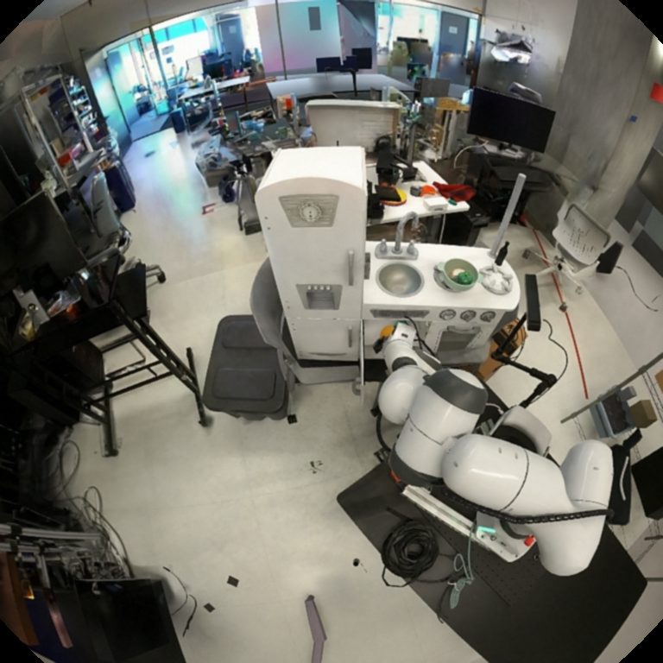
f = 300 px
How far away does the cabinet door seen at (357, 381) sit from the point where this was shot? About 0.917 meters
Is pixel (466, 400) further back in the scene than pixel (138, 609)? No
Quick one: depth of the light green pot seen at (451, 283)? About 0.870 meters
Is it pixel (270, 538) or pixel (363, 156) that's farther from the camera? Pixel (270, 538)
